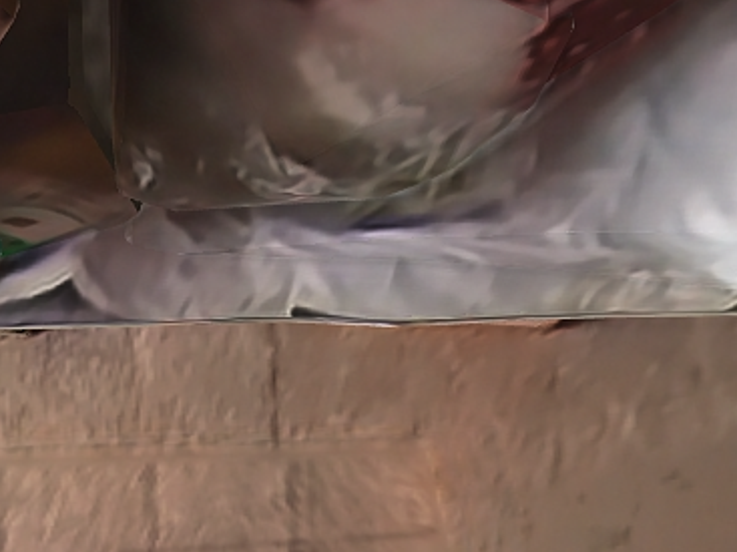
What distance is point <412, 207> from the camera at?
(A) 12.0 inches
(B) 17.6 inches
Answer: B
How much distance separates the camera from point <511, 221>?
(A) 6.5 inches
(B) 17.4 inches
(C) 28.5 inches
(D) 10.6 inches
Answer: B
I need to know: is point <151, 213> over 8.8 inches from the camera?
(A) No
(B) Yes
Answer: B
Point <679, 159>: more than 41 inches from the lens or not?
(A) No
(B) Yes
Answer: A
What distance is point <231, 49> from the camera at?
(A) 40.4 inches
(B) 14.1 inches
(C) 68.2 inches
(D) 23.9 inches
Answer: B
Give me the depth of point <195, 35>.
(A) 8.7 inches
(B) 36.3 inches
(C) 14.0 inches
(D) 22.6 inches
Answer: C
